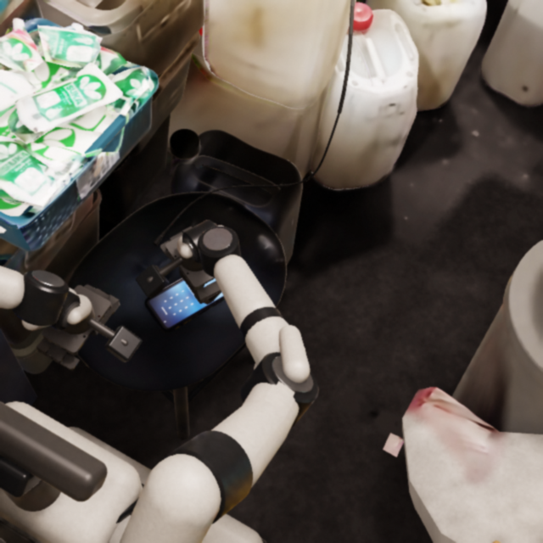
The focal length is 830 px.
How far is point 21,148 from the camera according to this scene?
3.943 ft

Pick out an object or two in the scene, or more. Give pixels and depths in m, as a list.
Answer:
- green white pouch (70, 53): 1.291 m
- blue basket (39, 224): 1.221 m

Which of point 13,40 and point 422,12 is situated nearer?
point 13,40

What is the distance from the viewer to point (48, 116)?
3.949 ft

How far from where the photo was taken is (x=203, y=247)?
1.265m

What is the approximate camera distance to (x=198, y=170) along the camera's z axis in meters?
1.772

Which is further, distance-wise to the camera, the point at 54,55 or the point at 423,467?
the point at 423,467

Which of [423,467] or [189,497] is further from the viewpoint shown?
[423,467]

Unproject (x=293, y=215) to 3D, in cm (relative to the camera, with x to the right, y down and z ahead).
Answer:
(5.0, -12.5, 182.4)

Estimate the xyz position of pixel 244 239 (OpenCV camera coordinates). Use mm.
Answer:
(-53, -63, 1634)

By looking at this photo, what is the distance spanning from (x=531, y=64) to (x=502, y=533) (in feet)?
4.356

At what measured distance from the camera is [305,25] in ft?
5.086

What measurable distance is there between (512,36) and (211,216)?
106.0cm

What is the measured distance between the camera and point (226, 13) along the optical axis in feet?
5.254

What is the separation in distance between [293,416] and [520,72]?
1562 mm

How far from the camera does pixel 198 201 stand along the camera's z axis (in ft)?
5.480

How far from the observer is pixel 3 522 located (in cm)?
102.3

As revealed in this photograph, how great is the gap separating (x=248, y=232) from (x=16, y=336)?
50.8 centimetres
